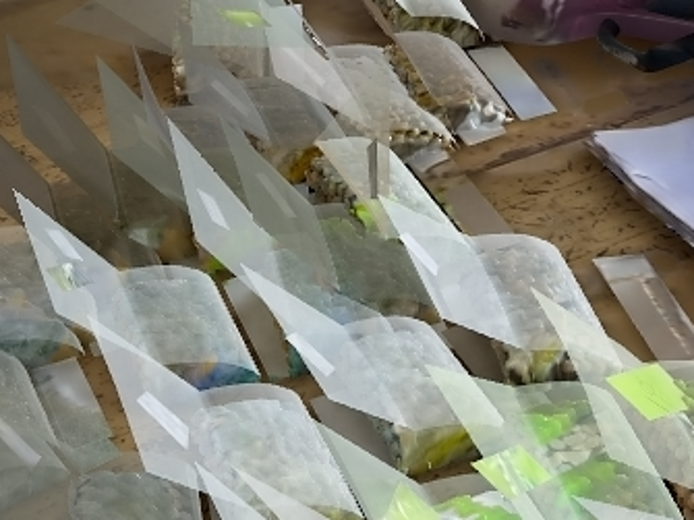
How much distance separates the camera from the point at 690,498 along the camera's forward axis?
674mm

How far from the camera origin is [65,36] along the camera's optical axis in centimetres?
113.3

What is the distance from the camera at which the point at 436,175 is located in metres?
0.928

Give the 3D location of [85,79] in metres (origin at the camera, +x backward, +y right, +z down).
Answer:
(-1.079, -0.176, -0.122)

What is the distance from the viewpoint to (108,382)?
820 millimetres

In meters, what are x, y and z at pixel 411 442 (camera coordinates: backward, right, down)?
(-0.729, 0.029, 0.083)

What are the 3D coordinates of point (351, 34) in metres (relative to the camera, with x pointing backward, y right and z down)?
(-1.085, 0.002, -0.151)

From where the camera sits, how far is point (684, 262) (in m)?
0.846

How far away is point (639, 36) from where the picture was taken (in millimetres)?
1019

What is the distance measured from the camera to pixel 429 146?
943 mm

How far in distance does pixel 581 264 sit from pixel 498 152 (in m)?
0.120

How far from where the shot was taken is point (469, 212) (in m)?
0.896

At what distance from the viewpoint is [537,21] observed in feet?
3.356
